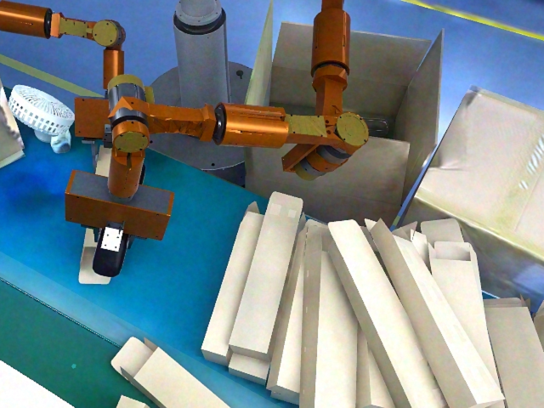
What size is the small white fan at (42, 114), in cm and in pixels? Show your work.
Actual span ≈ 16.7 cm
Edge pixels: (12, 90), (71, 137)
Apparent span = √((71 - 12)² + (137 - 90)²) = 75 px
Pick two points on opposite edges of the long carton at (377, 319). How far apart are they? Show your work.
Actual span ≈ 6.9 cm
Edge pixels: (361, 327), (403, 308)
Apparent span = √((403 - 361)² + (327 - 308)²) = 46 px
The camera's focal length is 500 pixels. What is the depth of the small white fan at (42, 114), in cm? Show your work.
Distance from the camera = focal length · actual span / apparent span = 500 · 16.7 / 75 = 111.3 cm
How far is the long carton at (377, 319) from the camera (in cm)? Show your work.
Distance from the camera = focal length · actual span / apparent span = 500 · 6.9 / 46 = 75.0 cm
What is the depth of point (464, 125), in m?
1.08
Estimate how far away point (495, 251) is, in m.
0.96
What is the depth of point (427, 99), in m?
1.12
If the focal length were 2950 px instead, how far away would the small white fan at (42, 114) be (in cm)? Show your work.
Distance from the camera = focal length · actual span / apparent span = 2950 · 16.7 / 75 = 656.9 cm
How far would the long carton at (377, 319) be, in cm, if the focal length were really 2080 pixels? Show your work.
Distance from the camera = focal length · actual span / apparent span = 2080 · 6.9 / 46 = 312.0 cm
